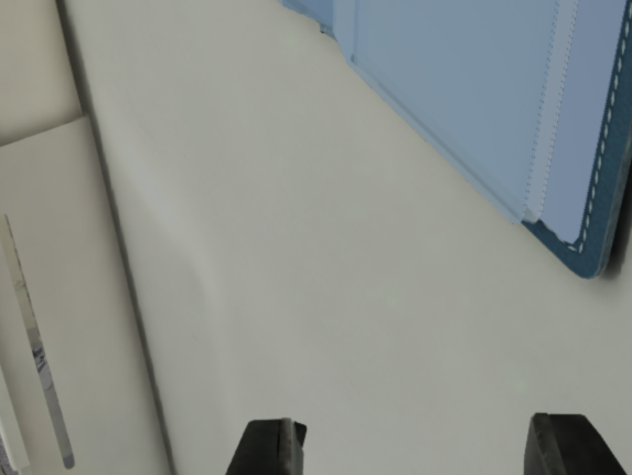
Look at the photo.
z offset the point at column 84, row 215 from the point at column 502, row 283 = 230 mm
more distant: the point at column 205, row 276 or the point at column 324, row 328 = the point at column 205, row 276
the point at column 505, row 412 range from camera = 240 mm
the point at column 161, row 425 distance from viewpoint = 513 mm
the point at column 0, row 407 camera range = 461 mm
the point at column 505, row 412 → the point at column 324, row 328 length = 79 mm
